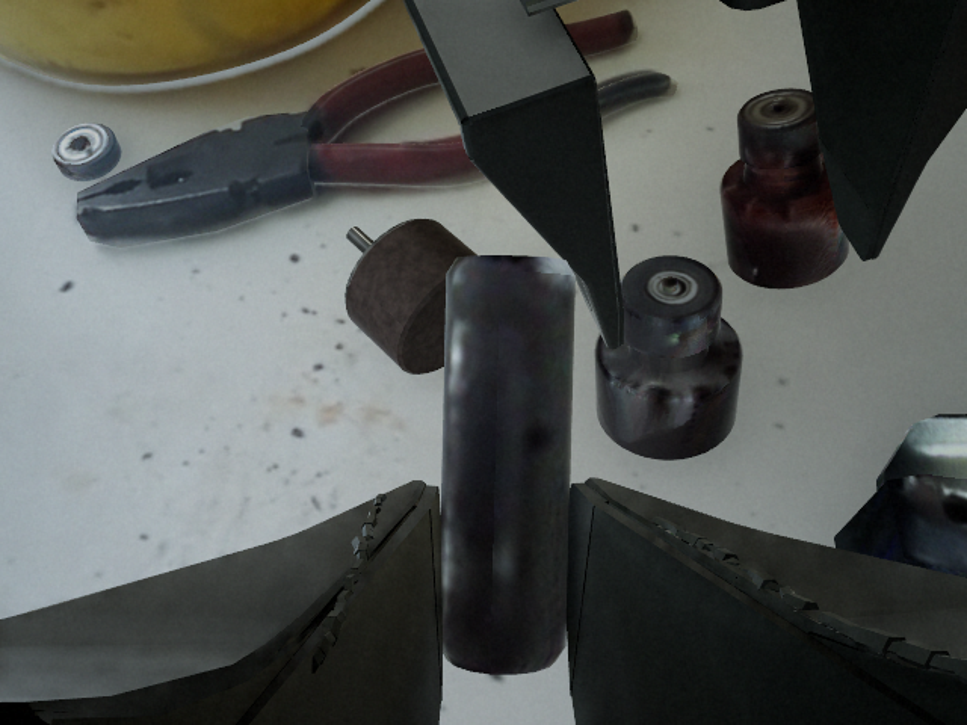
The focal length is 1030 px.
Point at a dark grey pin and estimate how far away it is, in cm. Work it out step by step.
Location: (512, 325)
Edges: (500, 675), (511, 255)
Size in pixels = √((511 - 500)² + (675 - 255)²) = 420 px
Physical size ≈ 3.7 cm
Depth = focal length · physical size / size in pixels = 1030 · 3.7 / 420 = 9.1 cm
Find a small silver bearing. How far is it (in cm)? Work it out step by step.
Location: (94, 154)
Edges: (57, 167), (116, 137)
Size in pixels = √((116 - 57)² + (167 - 137)²) = 66 px
Physical size ≈ 2.1 cm
Depth = focal length · physical size / size in pixels = 1030 · 2.1 / 66 = 32.8 cm
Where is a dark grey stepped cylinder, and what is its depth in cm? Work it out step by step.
Location: (665, 394)
Edges: (668, 255), (668, 460)
Size in pixels = 460 - 255 = 205 px
Physical size ≈ 5.2 cm
Depth = focal length · physical size / size in pixels = 1030 · 5.2 / 205 = 26.1 cm
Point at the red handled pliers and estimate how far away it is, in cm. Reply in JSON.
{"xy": [127, 215], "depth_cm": 31.7}
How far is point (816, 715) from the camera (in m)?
0.032
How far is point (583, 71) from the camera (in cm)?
15.0
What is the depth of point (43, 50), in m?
0.345
